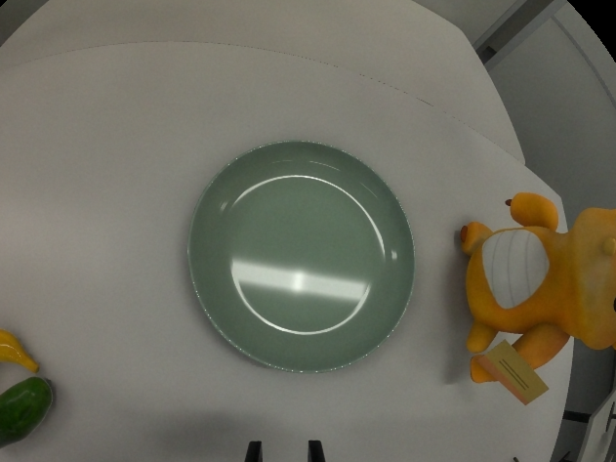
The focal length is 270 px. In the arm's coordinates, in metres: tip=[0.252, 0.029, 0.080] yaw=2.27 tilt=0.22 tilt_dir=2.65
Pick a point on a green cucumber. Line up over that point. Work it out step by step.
Green cucumber: pixel (27, 396)
Going straight down, the gripper lands at: (264, 405)
Error right in the picture ≈ -0.214 m
Error up in the picture ≈ -0.006 m, after correcting for the viewing angle (in raw pixels, the point is above the landing spot)
Picture right, in the arm's axes = (cos(yaw), sin(yaw)) = (cos(2.27), sin(2.27)) = (-0.644, 0.765)
Picture up, in the arm's axes = (-sin(yaw), cos(yaw)) = (-0.765, -0.644)
Move = error right · picture right + error up · picture up = -0.214 · (-0.644, 0.765) + (-0.006) · (-0.765, -0.644) = (0.142, -0.160) m
Target = tip + move = (0.252, 0.029) + (0.142, -0.160) = (0.394, -0.131) m
Length of the move = √(0.142² + (-0.160)²) = 0.214 m
Lined up before moving (within 0.02 m)? 0.214 ≥ 0.02, so no
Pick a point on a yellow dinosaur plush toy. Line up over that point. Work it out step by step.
Yellow dinosaur plush toy: pixel (506, 274)
Going straight down, the gripper lands at: (264, 405)
Error right in the picture ≈ 0.200 m
Error up in the picture ≈ 0.105 m
Picture right, in the arm's axes = (cos(yaw), sin(yaw)) = (cos(2.27), sin(2.27)) = (-0.644, 0.765)
Picture up, in the arm's axes = (-sin(yaw), cos(yaw)) = (-0.765, -0.644)
Move = error right · picture right + error up · picture up = 0.200 · (-0.644, 0.765) + 0.105 · (-0.765, -0.644) = (-0.209, 0.085) m
Target = tip + move = (0.252, 0.029) + (-0.209, 0.085) = (0.043, 0.114) m
Length of the move = √((-0.209)² + 0.085²) = 0.226 m
Lined up before moving (within 0.02 m)? 0.226 ≥ 0.02, so no
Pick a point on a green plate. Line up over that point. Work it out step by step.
Green plate: pixel (318, 292)
Going straight down, the gripper lands at: (264, 405)
Error right in the picture ≈ 0.046 m
Error up in the picture ≈ 0.098 m
Picture right, in the arm's axes = (cos(yaw), sin(yaw)) = (cos(2.27), sin(2.27)) = (-0.644, 0.765)
Picture up, in the arm's axes = (-sin(yaw), cos(yaw)) = (-0.765, -0.644)
Move = error right · picture right + error up · picture up = 0.046 · (-0.644, 0.765) + 0.098 · (-0.765, -0.644) = (-0.105, -0.028) m
Target = tip + move = (0.252, 0.029) + (-0.105, -0.028) = (0.147, 0.001) m
Length of the move = √((-0.105)² + (-0.028)²) = 0.109 m
Lined up before moving (within 0.02 m)? 0.109 ≥ 0.02, so no
